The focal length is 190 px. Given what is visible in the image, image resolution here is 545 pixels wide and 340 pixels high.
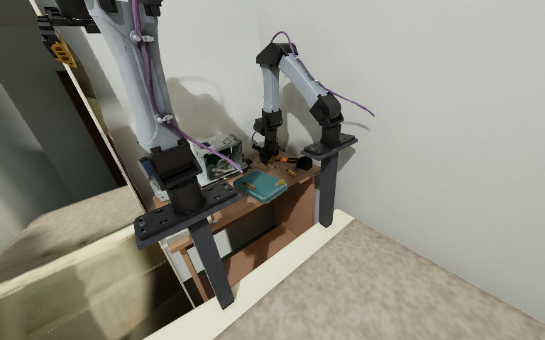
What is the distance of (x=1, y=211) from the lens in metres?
0.51

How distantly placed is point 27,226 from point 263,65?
0.89 meters

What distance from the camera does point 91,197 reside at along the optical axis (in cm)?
61.5

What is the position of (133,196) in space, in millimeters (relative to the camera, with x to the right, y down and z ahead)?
(-511, 98, 687)

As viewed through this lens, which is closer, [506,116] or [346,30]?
[506,116]

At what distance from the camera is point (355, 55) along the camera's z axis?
2.100ft

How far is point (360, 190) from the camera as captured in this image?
2.702 ft

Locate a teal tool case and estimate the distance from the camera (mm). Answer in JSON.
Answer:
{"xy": [267, 188], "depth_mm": 745}

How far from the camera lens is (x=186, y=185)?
0.35m

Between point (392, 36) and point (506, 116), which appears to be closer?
point (506, 116)

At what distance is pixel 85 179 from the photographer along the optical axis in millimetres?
597

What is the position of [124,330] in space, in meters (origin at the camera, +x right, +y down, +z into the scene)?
(-0.607, 0.660, 0.769)

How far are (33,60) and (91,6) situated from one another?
1.677 ft

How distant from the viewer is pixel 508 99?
42.1 centimetres

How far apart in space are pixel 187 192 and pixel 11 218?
591 mm

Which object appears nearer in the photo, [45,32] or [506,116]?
[45,32]

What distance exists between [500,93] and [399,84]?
213 mm

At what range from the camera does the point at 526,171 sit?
1.432 ft
